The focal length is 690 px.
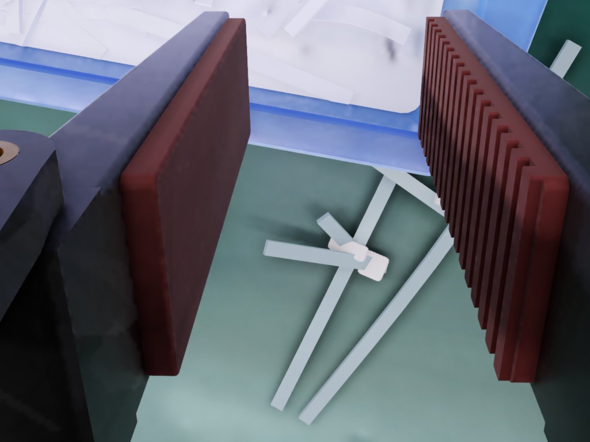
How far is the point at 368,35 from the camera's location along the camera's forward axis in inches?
6.92

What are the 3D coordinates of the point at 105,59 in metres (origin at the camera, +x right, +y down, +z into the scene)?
(-0.049, -0.042, 0.180)

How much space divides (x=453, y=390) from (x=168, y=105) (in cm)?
19.5

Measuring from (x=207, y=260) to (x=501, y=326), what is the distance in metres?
0.035

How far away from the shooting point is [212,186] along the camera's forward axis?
0.280 ft

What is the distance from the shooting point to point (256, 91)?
171mm

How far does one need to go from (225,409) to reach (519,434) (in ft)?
0.342

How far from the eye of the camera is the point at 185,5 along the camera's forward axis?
177 mm

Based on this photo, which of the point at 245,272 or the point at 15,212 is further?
the point at 245,272

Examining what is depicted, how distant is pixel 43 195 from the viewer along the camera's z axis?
44 mm

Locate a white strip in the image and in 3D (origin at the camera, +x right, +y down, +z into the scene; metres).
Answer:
(377,328), at (0.028, 0.037, 0.235)

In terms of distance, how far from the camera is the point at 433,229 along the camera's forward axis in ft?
0.762

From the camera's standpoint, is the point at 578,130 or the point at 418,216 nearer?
the point at 578,130

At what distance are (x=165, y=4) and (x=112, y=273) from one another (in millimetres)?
137

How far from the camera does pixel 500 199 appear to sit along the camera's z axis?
6.6cm

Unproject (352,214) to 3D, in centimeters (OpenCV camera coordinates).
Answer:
(1.9, -0.2, 23.3)

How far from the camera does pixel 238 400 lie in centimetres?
24.7

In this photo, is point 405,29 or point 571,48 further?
point 571,48
